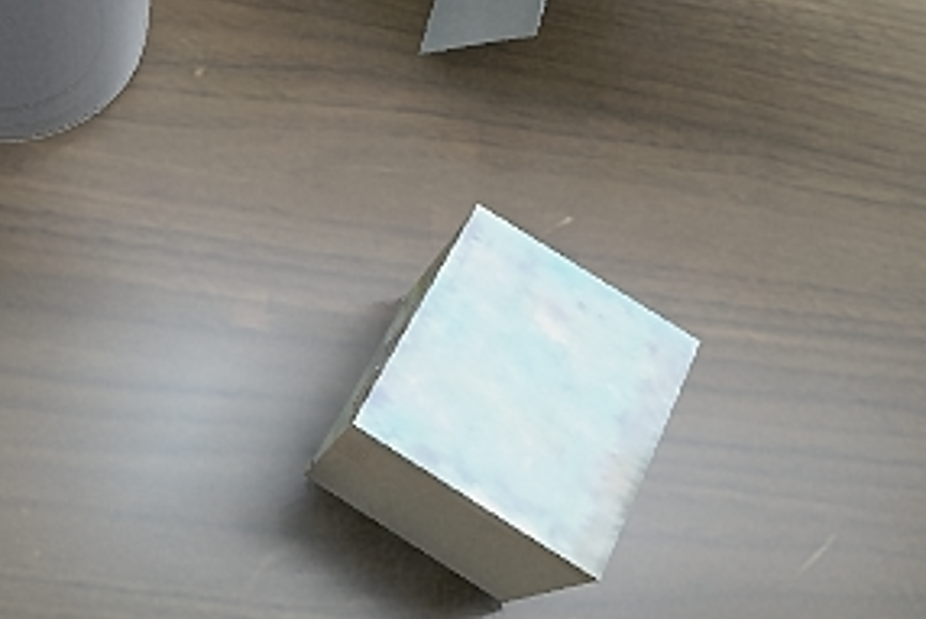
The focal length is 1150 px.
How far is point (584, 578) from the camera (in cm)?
20.8
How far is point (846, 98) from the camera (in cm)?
33.3
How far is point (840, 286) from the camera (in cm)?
30.5
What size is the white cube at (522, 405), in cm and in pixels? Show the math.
True span ≈ 7.2 cm
Opposite edges: (430, 556), (601, 279)
Apparent span = √((601 − 430)² + (556 − 279)²) = 326 px
